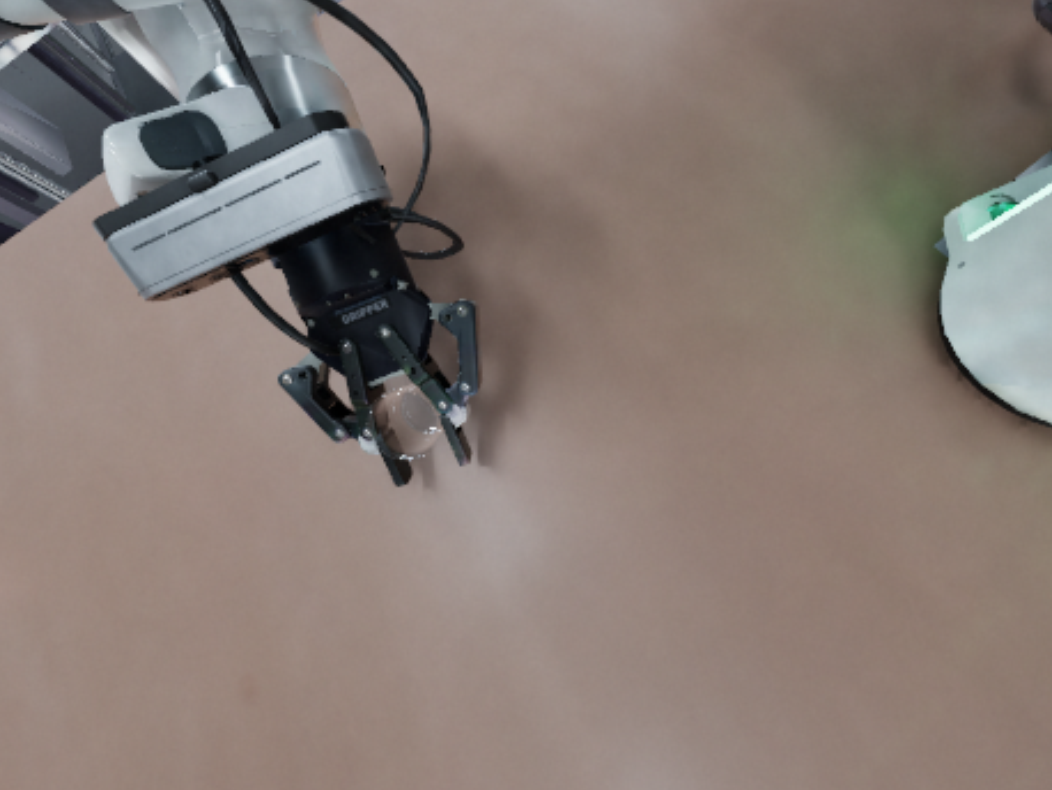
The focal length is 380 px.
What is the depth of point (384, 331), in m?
0.231
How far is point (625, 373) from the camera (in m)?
0.288
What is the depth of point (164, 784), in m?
0.288
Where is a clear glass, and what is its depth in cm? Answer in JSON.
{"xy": [403, 412], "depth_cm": 28.0}
